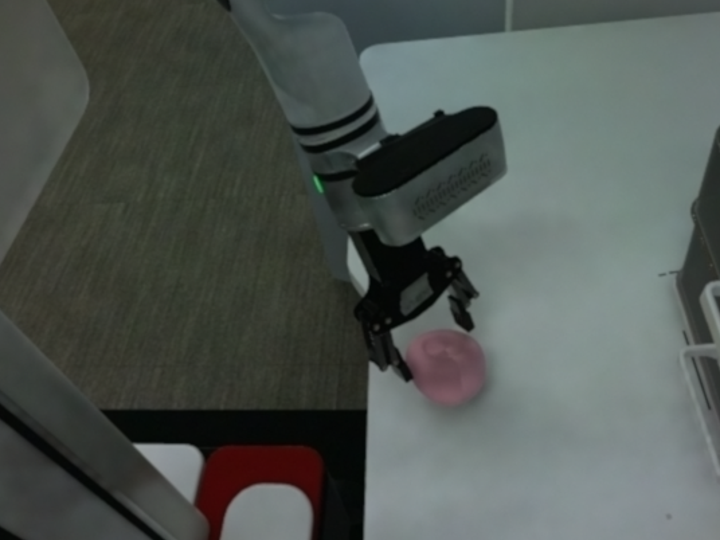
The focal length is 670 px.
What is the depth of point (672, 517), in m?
0.48
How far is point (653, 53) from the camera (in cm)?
82.9
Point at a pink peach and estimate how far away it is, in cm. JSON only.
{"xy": [441, 371], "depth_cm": 52.7}
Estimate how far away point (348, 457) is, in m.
1.30
